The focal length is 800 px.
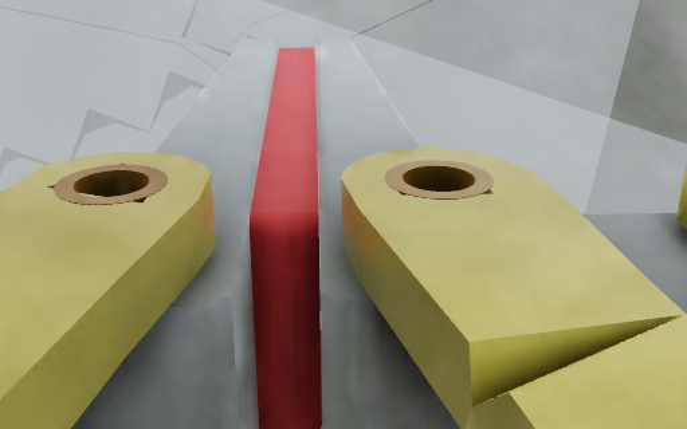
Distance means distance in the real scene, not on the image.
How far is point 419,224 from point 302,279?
0.018 meters

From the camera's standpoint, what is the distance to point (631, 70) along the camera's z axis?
0.141 metres

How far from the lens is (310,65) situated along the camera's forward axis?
9.4 cm

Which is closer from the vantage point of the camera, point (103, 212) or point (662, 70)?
point (103, 212)

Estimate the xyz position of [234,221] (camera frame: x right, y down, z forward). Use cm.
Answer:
(-0.7, 0.0, 5.0)

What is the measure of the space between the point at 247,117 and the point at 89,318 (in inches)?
1.66

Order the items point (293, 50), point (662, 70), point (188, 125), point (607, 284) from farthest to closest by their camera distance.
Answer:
point (662, 70)
point (293, 50)
point (188, 125)
point (607, 284)

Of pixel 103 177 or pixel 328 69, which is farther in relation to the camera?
pixel 328 69

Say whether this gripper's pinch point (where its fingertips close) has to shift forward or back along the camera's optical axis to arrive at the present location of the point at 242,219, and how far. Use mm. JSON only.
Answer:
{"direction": "back", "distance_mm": 56}

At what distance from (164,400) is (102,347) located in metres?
0.011

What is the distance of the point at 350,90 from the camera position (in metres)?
0.080

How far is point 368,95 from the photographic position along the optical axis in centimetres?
7.8

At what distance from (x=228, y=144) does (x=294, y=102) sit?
16 mm

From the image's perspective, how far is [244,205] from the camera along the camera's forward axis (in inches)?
2.09

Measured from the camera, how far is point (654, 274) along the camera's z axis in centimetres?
4.4

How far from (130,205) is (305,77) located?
51mm

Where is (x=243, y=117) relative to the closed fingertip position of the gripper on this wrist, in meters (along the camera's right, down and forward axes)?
(-0.003, 0.003, -0.036)

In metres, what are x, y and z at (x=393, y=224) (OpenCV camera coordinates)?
(0.002, 0.000, 0.039)

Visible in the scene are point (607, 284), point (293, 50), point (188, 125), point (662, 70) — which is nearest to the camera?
point (607, 284)

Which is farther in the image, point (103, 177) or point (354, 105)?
point (354, 105)

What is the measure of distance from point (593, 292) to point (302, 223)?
0.025 metres

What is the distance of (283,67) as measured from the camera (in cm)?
9.3

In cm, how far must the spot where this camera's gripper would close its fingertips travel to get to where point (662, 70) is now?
7.2

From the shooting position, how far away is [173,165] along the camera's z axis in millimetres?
46

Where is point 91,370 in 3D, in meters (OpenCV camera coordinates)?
(-0.010, 0.006, 0.032)

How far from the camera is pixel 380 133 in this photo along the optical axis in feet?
0.220
